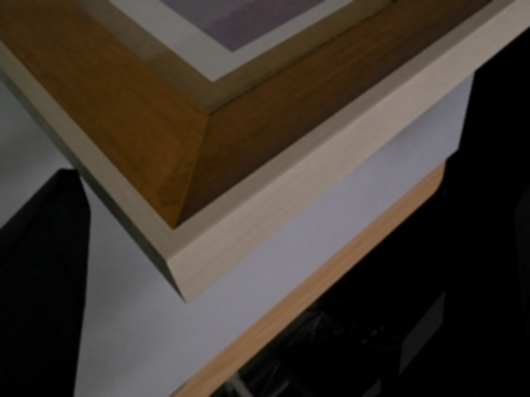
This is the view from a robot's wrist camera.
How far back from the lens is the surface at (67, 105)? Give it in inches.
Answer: The distance from the camera to the surface at (67, 105) is 3.0 in.
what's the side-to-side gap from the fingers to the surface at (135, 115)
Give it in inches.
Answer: Seen from the wrist camera, the surface at (135, 115) is offset from the fingertips by 1.4 in left.
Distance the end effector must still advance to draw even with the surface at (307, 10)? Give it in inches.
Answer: The fingertips would draw even with the surface at (307, 10) after a forward move of 2.3 in.
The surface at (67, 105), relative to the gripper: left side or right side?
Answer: In the photo, the surface at (67, 105) is found to the left of the gripper.
